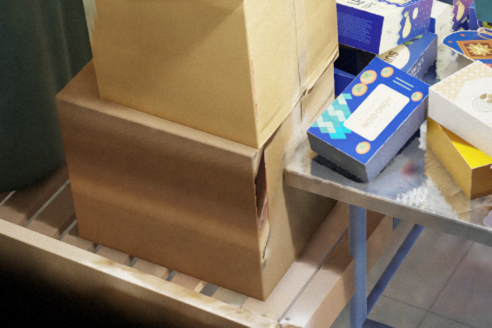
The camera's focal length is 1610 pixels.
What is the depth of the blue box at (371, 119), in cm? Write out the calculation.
True span ≈ 16.5 cm
Endpoints: (332, 162), (411, 75)
Apparent span = √((411 − 332)² + (162 − 75)²) = 118 px
Depth = focal length × true span ÷ apparent span = 1610 × 16.5 ÷ 118 = 225.1 cm
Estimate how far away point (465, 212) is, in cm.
215.4
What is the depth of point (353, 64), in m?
2.322
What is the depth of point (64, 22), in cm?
250.7
